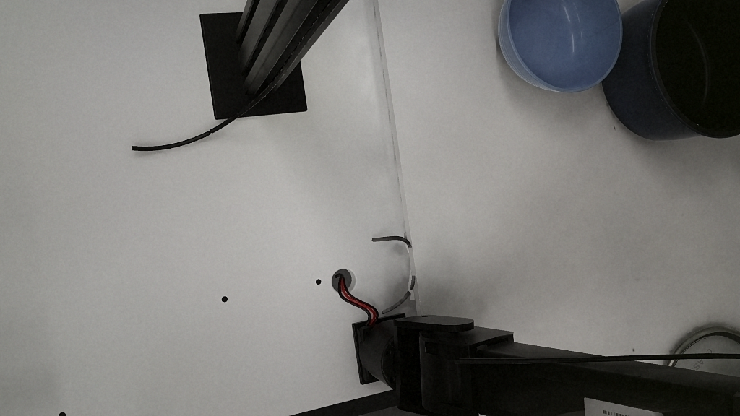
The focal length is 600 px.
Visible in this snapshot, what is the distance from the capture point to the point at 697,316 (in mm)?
708

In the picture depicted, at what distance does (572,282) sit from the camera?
65.4cm

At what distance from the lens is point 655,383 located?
376 millimetres

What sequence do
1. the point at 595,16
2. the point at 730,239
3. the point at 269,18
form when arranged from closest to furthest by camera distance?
the point at 269,18 < the point at 595,16 < the point at 730,239

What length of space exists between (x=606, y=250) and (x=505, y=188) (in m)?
0.144

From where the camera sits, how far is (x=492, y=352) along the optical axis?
470mm

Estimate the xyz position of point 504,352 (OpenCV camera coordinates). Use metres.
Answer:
(0.104, 0.111, 0.464)

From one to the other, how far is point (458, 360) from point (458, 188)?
20.3 centimetres

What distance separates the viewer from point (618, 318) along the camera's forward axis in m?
0.673

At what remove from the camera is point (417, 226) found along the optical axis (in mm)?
599

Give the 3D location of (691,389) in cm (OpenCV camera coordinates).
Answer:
(19.2, 10.8, 36.1)

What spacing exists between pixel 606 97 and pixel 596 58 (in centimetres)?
5.6

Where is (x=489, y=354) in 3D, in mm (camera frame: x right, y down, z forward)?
(93, 114, 468)

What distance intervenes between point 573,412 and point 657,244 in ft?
1.150

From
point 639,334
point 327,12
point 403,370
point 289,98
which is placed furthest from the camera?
point 639,334

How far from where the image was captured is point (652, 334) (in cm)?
68.7

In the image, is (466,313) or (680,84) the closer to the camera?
(466,313)

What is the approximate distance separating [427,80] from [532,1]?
148 mm

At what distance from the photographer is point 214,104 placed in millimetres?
567

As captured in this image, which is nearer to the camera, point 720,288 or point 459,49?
point 459,49

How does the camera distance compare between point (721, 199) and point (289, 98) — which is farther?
point (721, 199)

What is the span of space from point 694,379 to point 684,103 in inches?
17.06

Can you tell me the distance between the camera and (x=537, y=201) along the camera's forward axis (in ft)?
2.109
